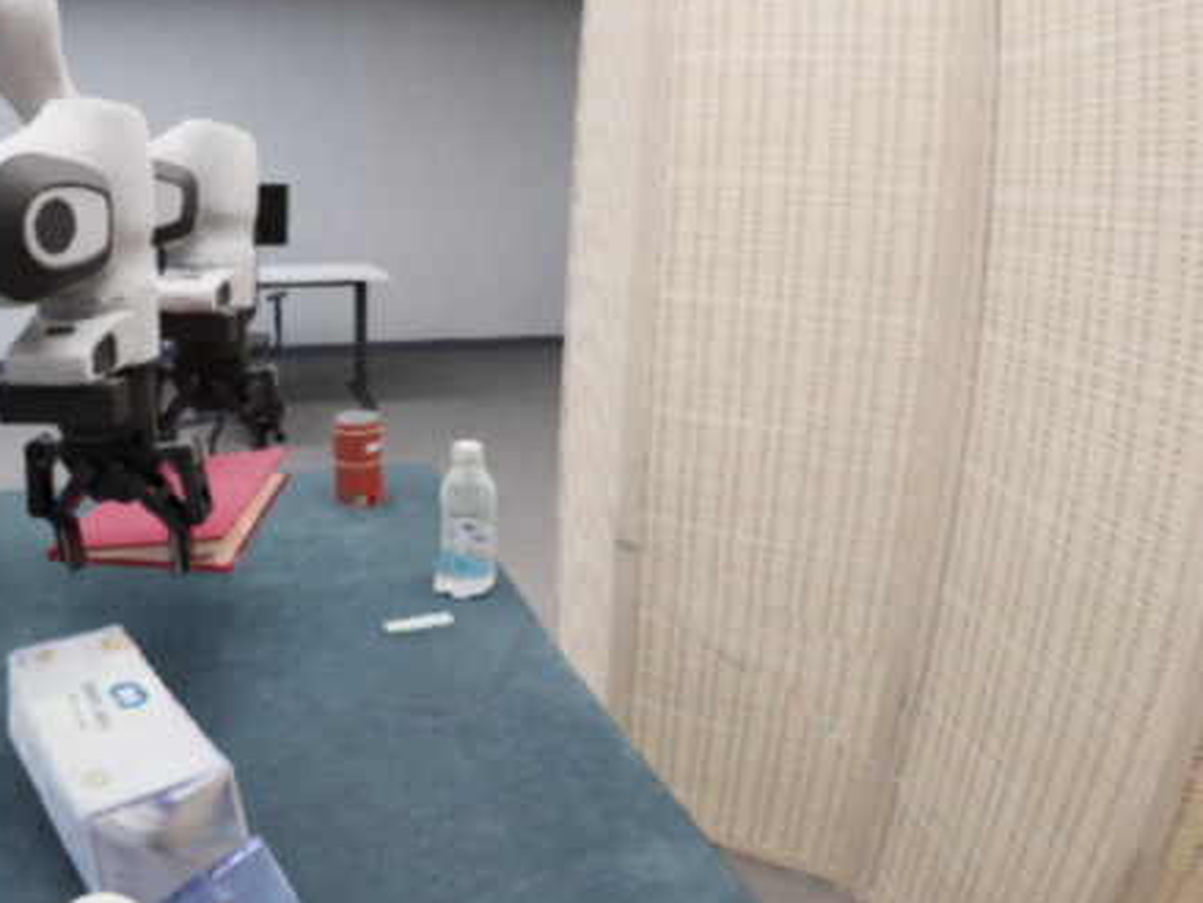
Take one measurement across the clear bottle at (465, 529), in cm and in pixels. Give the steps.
Actual size ≈ 13.8 cm
Endpoints: (465, 465), (465, 597)
Size in pixels = 597 - 465 = 132 px
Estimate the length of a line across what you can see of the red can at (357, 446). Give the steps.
Actual size ≈ 12.6 cm
Endpoints: (357, 410), (357, 505)
Size in pixels = 505 - 410 = 95 px
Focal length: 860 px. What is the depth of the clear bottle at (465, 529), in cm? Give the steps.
Depth = focal length × actual size / size in pixels = 860 × 13.8 / 132 = 89.9 cm
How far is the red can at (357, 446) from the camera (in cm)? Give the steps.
Depth = focal length × actual size / size in pixels = 860 × 12.6 / 95 = 114.1 cm
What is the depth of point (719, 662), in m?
1.369
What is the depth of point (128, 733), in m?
0.417
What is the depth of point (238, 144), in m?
0.722
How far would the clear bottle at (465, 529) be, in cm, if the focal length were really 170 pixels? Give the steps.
Depth = focal length × actual size / size in pixels = 170 × 13.8 / 132 = 17.8 cm
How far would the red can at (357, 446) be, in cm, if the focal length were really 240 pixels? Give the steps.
Depth = focal length × actual size / size in pixels = 240 × 12.6 / 95 = 31.8 cm
